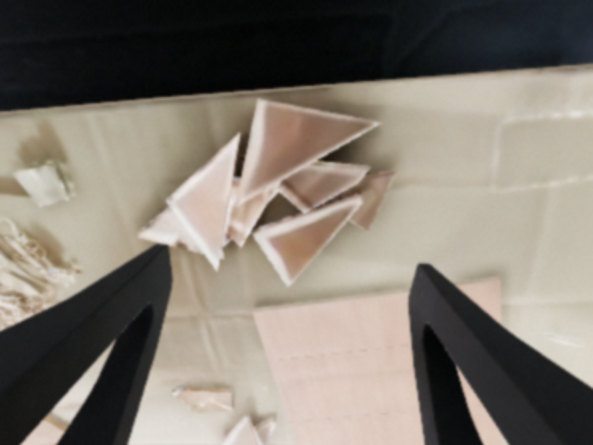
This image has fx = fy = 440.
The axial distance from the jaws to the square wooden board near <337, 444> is 6 centimeters.
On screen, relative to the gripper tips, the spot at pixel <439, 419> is lower.
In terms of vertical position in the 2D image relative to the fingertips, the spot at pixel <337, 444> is further down.
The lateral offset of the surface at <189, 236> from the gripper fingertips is 5 centimeters to the left.
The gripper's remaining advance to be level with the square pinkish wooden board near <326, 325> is 7 centimeters.
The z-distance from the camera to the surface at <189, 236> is 19 centimeters.
